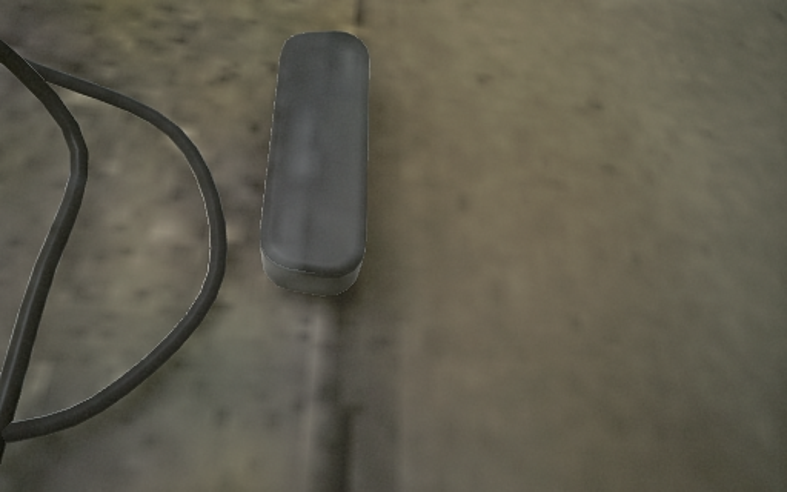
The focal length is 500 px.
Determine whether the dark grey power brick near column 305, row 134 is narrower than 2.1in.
yep
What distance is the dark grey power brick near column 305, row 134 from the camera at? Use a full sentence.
The camera sees the dark grey power brick near column 305, row 134 at a depth of 7.1in.
